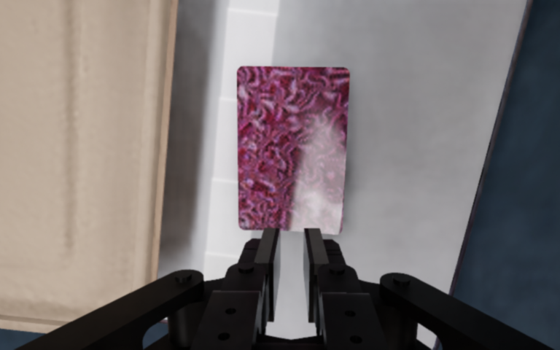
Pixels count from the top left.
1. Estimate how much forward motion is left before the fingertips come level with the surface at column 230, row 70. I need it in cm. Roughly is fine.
5
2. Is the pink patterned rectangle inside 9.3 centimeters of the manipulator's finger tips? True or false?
True
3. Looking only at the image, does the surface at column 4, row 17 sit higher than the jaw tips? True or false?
True
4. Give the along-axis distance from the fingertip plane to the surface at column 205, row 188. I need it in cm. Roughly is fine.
5
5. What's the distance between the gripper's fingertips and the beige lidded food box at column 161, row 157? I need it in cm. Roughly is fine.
7
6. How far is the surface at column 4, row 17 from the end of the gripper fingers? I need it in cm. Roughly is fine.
15
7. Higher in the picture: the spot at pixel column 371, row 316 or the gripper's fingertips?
The gripper's fingertips
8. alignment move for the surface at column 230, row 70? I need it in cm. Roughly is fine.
left: 3; up: 8
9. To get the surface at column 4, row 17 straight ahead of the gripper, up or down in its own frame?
up
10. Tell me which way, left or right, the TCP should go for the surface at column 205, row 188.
left
